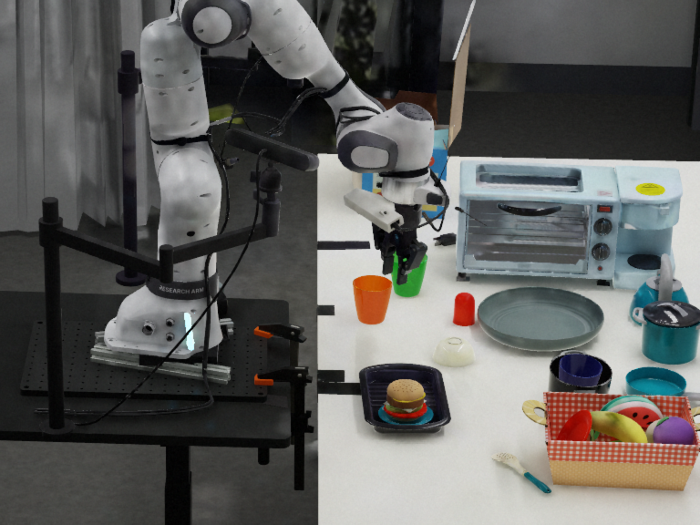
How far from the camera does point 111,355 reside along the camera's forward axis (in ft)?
14.095

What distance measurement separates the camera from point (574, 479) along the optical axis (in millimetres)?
3902

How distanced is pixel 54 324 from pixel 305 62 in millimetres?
650

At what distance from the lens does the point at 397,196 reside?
423.4 centimetres

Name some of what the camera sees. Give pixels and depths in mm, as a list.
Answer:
- grey plate (574, 324): 4482 mm
- light blue toaster oven (550, 203): 4582 mm
- orange cup (368, 299): 4442 mm
- burger toy (404, 398): 4067 mm
- skimmer (542, 487): 3885 mm

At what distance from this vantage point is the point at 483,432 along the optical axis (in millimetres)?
4081

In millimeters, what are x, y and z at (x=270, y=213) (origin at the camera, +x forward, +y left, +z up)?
(3880, 136, 83)

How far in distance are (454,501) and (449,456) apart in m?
0.160

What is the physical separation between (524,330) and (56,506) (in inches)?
56.30

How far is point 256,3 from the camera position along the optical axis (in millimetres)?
4044

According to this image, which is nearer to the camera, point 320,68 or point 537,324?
point 320,68

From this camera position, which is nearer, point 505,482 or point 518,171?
point 505,482

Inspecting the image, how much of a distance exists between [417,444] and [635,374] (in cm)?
49.1

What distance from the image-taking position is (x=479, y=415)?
4.141m

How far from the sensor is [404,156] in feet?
13.757

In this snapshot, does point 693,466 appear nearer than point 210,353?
Yes

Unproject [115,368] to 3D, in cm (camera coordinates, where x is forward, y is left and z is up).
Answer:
(429.2, 44.2, -20.0)

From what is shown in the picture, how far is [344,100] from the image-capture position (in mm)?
4265
